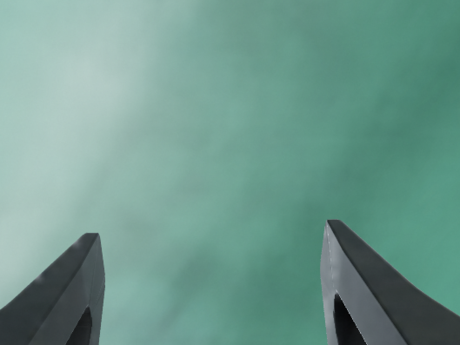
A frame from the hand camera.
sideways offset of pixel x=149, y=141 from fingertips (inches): left by 0.8
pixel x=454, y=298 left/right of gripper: right
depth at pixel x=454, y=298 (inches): 8.4
